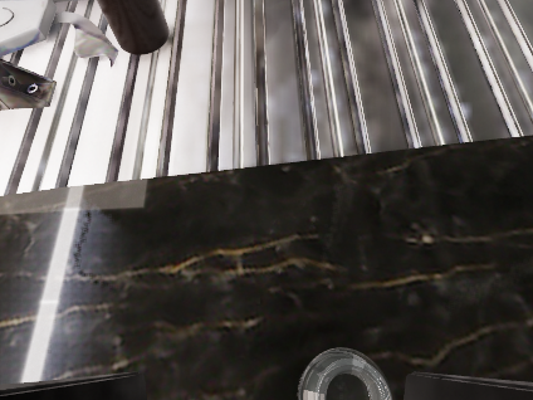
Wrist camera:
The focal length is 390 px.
Prompt: Do we move right or left to line up with the dark brown bottle located at (125, 10)?
Response: I'd say left.

Prompt: what is distance of the dark brown bottle located at (125, 10) to the camera
A rough figure will do.
Response: Depth: 13 inches.

Prompt: Robot, is the clear glass bottle located at (350, 385) under 9 inches from your finger tips?
Response: yes

Prompt: To line the tool tip up with the dark brown bottle located at (125, 10), do you move up or down in the image?
Response: Move the hand up.

